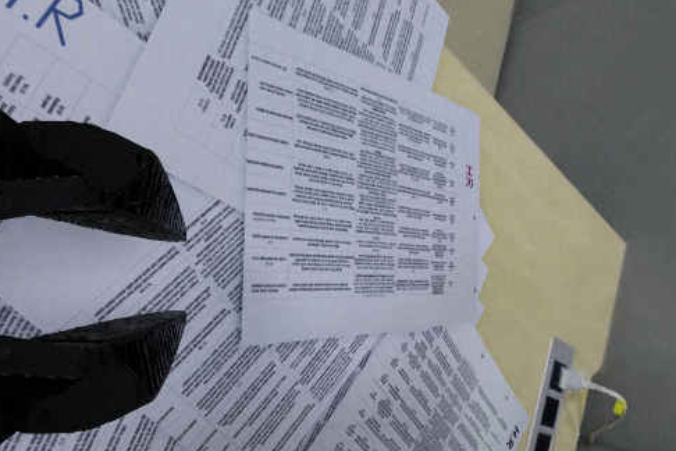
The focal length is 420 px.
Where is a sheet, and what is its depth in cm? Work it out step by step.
Pixel: (365, 249)
Edges: (358, 335), (365, 61)
Apparent size = √((365 - 358)² + (335 - 61)²) = 274 px
True size ≈ 20.7 cm
Depth = focal length × true size / apparent size = 420 × 20.7 / 274 = 31.7 cm
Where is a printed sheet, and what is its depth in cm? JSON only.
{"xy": [200, 32], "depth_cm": 24.5}
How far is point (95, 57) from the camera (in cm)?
21.6
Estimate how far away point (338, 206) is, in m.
0.307
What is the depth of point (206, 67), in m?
0.247
